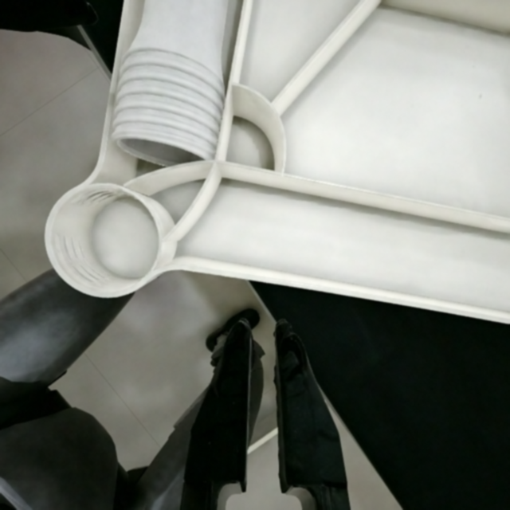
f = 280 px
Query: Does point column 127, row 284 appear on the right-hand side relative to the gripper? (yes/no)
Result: No
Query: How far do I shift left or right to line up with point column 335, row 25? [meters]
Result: Right: 0.047 meters
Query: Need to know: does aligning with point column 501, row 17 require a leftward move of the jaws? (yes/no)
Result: No
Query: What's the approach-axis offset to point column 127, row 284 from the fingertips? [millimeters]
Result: 42 millimeters
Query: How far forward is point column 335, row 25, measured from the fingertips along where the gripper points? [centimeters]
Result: 16.3 centimeters
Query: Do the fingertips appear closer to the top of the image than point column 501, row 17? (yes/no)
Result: No
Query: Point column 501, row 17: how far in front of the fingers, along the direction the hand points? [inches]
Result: 6.3 inches
